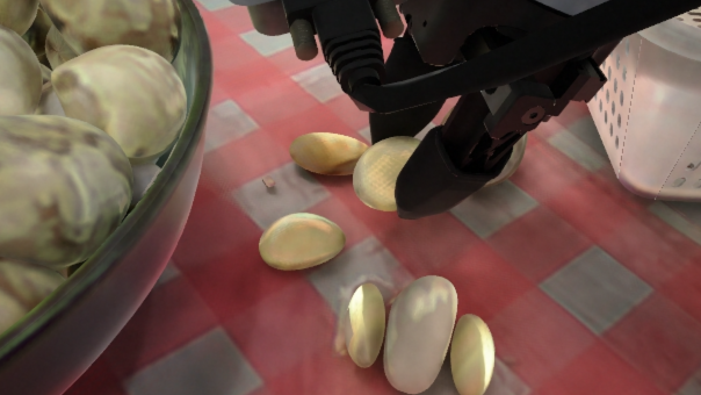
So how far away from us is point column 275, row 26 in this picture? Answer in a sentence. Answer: In camera coordinates, point column 275, row 26 has a depth of 14.9 centimeters.
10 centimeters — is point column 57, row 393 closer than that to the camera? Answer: nope
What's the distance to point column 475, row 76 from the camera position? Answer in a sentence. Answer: Relative to the camera, point column 475, row 76 sits at a depth of 10.4 centimeters.
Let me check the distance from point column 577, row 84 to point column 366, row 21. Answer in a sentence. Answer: As the crow flies, point column 577, row 84 to point column 366, row 21 is 7.8 centimeters.
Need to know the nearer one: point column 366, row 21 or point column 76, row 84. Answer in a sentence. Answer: Of point column 366, row 21 and point column 76, row 84, the camera is closer to point column 366, row 21.
